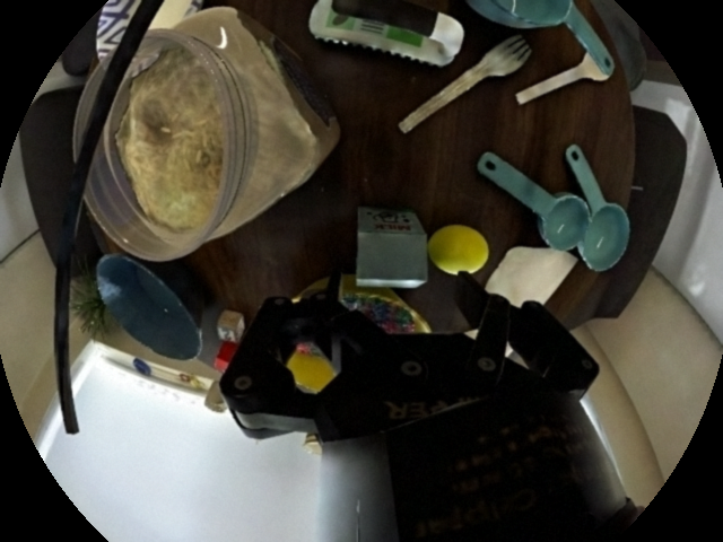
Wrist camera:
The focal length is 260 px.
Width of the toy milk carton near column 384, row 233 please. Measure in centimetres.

5.1 cm

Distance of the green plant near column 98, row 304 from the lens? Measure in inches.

28.7 in

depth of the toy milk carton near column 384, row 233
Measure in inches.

7.2 in

